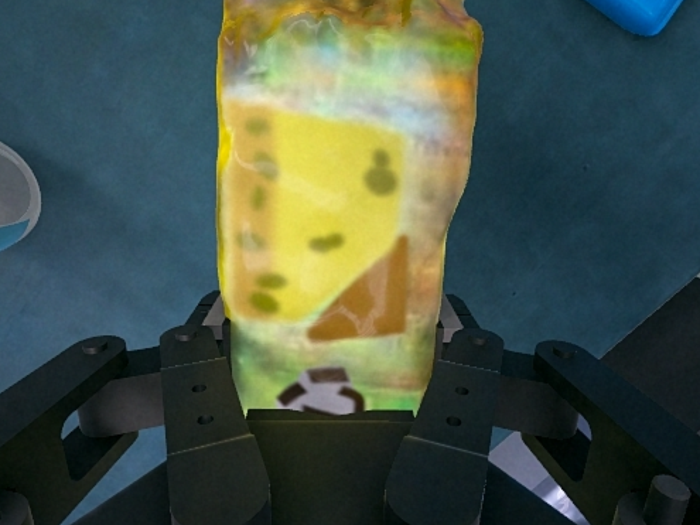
what depth is the spot at (453, 473) at
Give it in centimetres.
=> 6.4 cm
Give the depth of the spot at (655, 266) relative to the camera. Give it in centimetres.
=> 27.4 cm
How far into the scene is the spot at (84, 157), counting from the camera in centimetres?
=> 24.2 cm
How far does the spot at (485, 242) lie from the point of view of this shot in centimetres?
=> 26.5 cm
Depth to the spot at (194, 235), please. Give it in centimetres.
=> 25.8 cm
What depth does the camera see the spot at (313, 244) at in centimetres?
=> 11.2 cm
Find the real distance, not the image one, between the spot at (655, 266) and the spot at (485, 242). Give it in centimetres.
=> 10.0 cm
